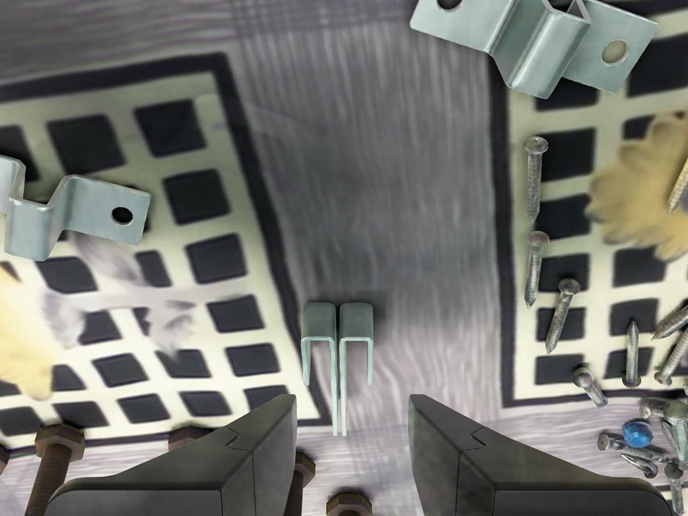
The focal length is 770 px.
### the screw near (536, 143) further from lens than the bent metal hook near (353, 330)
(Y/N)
N

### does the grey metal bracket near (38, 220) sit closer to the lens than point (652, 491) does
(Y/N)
N

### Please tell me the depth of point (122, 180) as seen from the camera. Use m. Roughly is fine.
0.18 meters

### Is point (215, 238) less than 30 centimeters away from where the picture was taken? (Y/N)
Y

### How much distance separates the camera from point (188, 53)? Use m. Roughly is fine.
0.16 meters

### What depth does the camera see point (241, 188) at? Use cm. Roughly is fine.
19 centimeters

